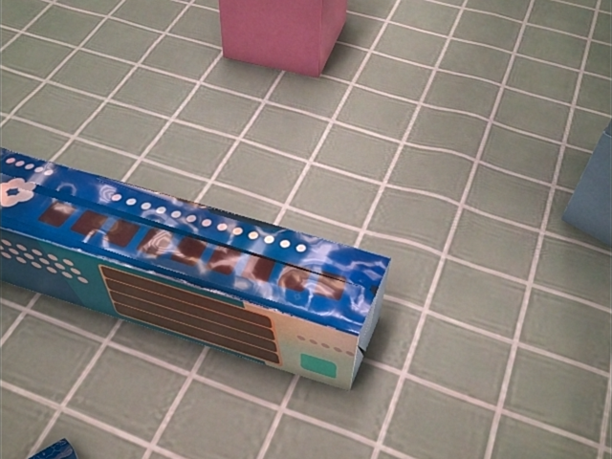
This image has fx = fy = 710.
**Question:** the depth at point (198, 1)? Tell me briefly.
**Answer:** About 53.8 cm.

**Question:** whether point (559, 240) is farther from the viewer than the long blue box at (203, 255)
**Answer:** yep

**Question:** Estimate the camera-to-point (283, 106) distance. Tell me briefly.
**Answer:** Looks like 46.7 cm.

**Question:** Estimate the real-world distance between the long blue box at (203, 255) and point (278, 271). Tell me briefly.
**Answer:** Looks like 3.6 cm.

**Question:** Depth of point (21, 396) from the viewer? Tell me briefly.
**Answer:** About 33.6 cm from the camera.

